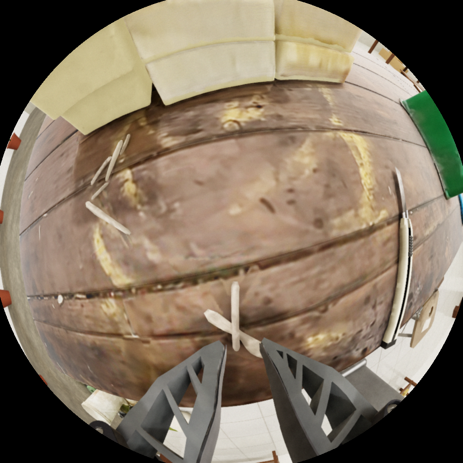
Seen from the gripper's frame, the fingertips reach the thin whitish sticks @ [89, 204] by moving 0.125 metres left, 0.079 metres up and 0.038 metres forward.
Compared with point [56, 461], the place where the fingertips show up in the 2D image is higher.
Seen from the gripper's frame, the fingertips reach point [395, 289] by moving 0.154 metres right, 0.000 metres up and 0.027 metres forward.
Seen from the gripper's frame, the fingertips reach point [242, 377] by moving 0.003 metres right, 0.056 metres down and 0.017 metres forward.
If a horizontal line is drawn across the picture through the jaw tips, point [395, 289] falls above it.
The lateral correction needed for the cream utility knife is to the right.
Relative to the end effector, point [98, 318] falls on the left.
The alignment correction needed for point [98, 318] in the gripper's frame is 0.120 metres left and 0.018 metres down.
